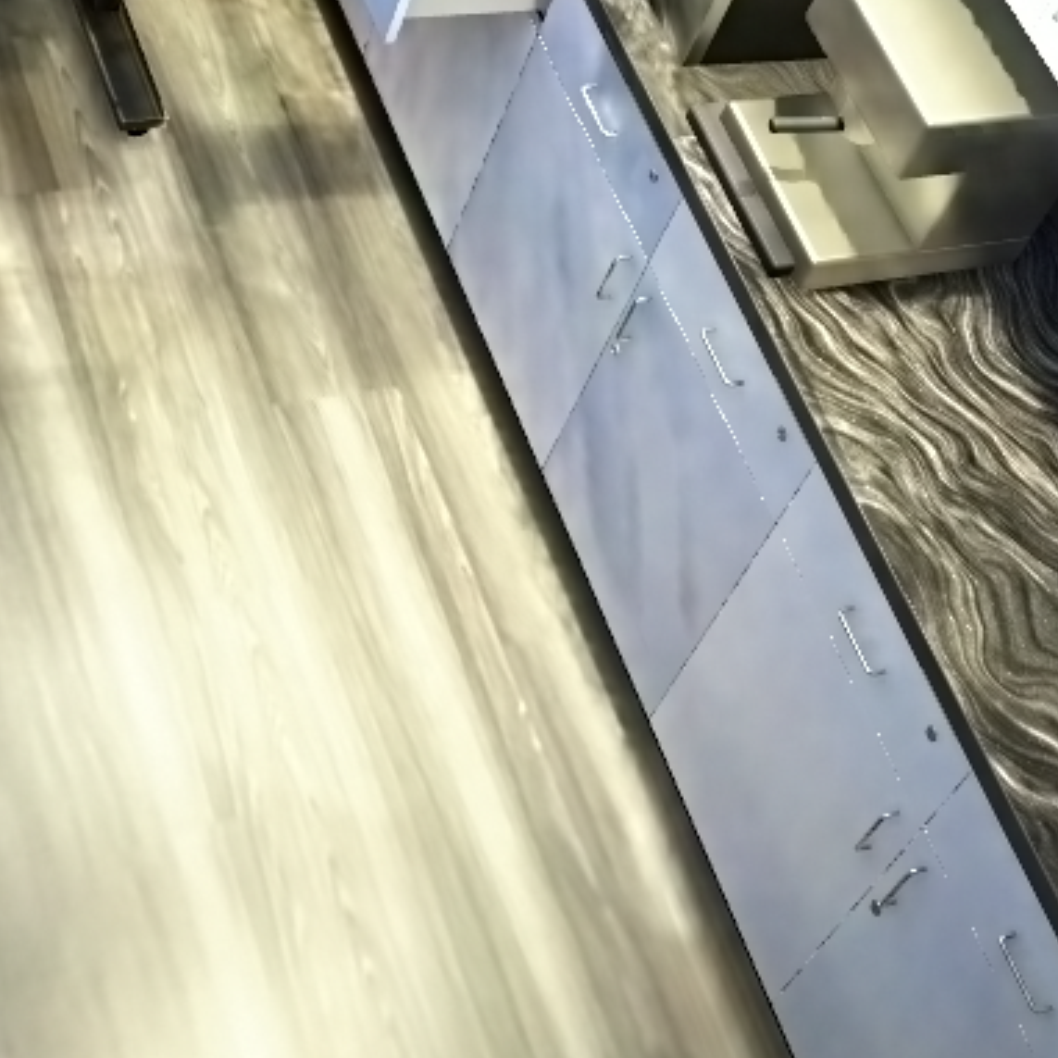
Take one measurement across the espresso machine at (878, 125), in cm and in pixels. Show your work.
Actual size ≈ 46.9 cm
Opposite edges: (806, 11), (969, 268)
Size in the image = √((969 − 806)² + (268 − 11)²) = 304 px
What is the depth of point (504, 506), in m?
4.121
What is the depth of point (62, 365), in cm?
399.5
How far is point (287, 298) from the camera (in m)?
4.254
